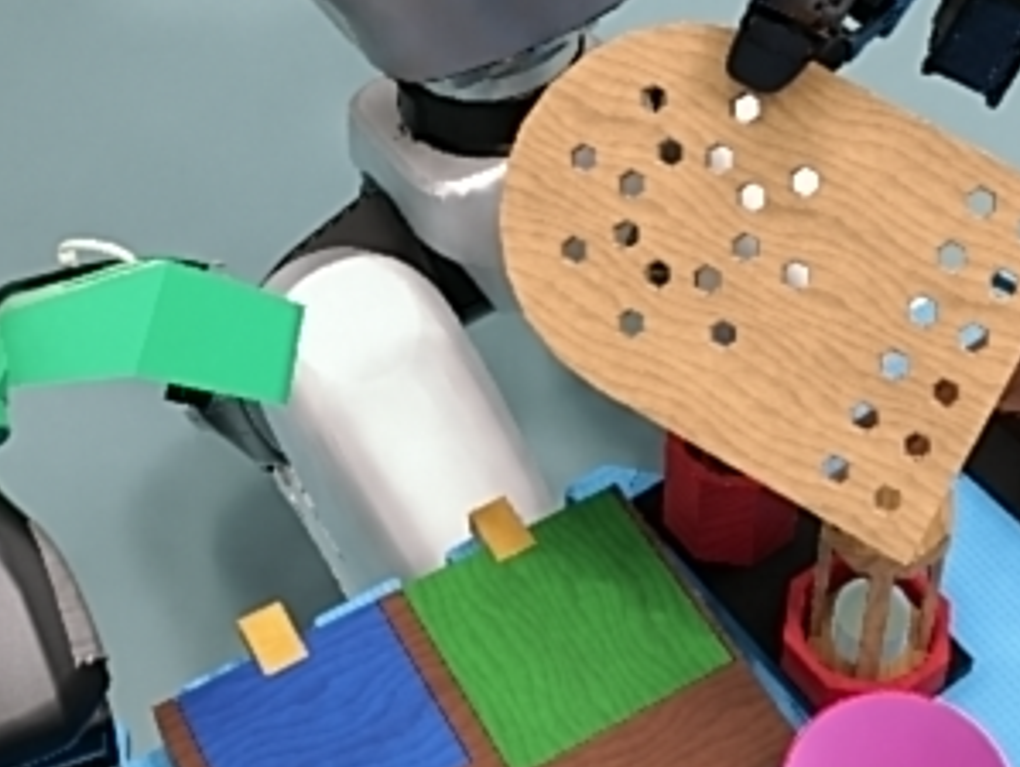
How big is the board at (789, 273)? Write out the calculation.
True size: about 17.4 cm
Edges: (520, 127), (1002, 389)
Apparent size = sqrt((1002 - 520)^2 + (389 - 127)^2) = 549 px
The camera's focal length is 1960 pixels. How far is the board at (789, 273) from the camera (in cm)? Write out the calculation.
Depth = focal length * true size / apparent size = 1960 * 17.4 / 549 = 62.1 cm
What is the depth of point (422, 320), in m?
0.89
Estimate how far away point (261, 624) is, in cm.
71.0
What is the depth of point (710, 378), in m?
0.62
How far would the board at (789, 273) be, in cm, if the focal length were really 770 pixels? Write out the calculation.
Depth = focal length * true size / apparent size = 770 * 17.4 / 549 = 24.4 cm
